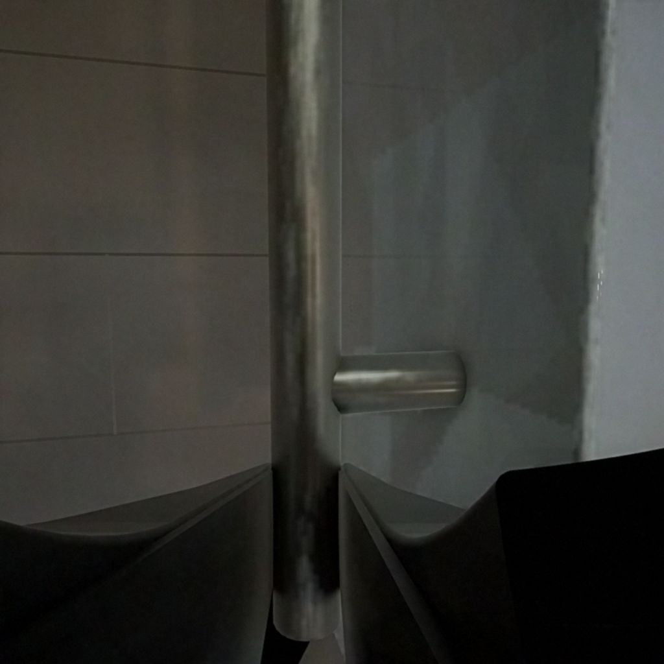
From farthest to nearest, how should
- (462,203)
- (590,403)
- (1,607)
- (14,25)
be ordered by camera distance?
(14,25)
(462,203)
(590,403)
(1,607)

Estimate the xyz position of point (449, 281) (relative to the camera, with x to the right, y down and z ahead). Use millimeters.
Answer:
(22, -9, 100)

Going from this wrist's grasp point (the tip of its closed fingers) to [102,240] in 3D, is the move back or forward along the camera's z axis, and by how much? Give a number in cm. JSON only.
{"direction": "forward", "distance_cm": 45.9}

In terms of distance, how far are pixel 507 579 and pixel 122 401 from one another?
623 mm

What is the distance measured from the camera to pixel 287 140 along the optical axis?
0.270 ft

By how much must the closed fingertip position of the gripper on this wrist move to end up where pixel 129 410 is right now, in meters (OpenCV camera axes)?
(-0.218, 0.056, 0.485)

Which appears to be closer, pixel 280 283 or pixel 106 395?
pixel 280 283

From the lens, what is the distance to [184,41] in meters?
0.57

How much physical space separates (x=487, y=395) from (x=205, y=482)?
1.918ft

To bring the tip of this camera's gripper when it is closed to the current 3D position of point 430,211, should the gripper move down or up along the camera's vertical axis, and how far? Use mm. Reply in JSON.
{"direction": "up", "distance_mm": 54}

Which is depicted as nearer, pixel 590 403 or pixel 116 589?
pixel 116 589

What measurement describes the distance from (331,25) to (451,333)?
0.06 m

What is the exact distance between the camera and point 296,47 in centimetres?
8.0

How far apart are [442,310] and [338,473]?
0.119ft

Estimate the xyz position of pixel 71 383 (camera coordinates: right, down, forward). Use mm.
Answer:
(-278, 55, 573)

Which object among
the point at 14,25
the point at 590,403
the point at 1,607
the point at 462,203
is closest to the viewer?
the point at 1,607

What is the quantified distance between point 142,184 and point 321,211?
0.54m

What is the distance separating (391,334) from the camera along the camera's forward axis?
0.426 feet

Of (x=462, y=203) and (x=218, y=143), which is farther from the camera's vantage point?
(x=218, y=143)

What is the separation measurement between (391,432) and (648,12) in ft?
0.31

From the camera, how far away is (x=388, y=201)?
0.13 metres

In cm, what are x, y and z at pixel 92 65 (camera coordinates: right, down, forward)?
(-24.4, -27.1, 54.6)

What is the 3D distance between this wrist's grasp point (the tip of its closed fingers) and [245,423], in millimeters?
534

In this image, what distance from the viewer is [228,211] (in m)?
0.60

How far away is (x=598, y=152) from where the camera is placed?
0.06 metres

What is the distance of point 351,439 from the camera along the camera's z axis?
0.546ft

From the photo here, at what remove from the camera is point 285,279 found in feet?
0.28
